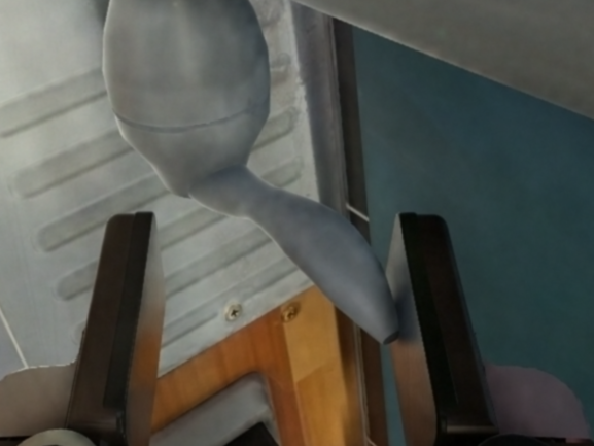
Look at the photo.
Input: Which sits closer to the camera, point [2, 374] or the gray faucet lever at [169, 56], in this frame?
Output: The gray faucet lever at [169, 56]
Input: Is point [299, 106] set back farther from the camera than point [145, 151]?
Output: Yes
Input: Tell me how far into the scene point [42, 157] sits, measured from the camera.
Output: 189 mm
Input: Measure the gray faucet lever at [169, 56] to point [2, 374], straight line.
Output: 172 mm
